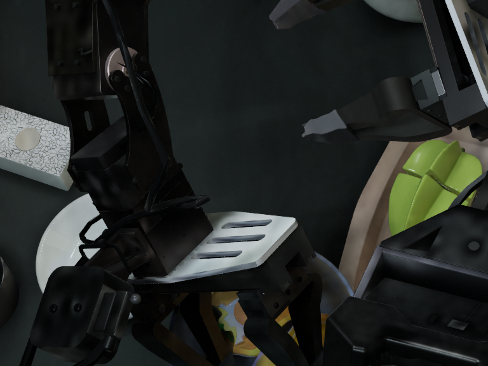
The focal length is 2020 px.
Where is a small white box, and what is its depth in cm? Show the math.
Location: (28, 149)
Opposite edges: (19, 174), (39, 117)
Apparent size = sqrt((39 - 19)**2 + (174 - 117)**2) = 60 px
Actual size ~ 4.1 cm
Depth = focal length * actual size / apparent size = 2020 * 4.1 / 60 = 138.0 cm
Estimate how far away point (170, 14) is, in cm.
142.7
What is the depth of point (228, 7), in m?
1.42
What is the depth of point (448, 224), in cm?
89.4
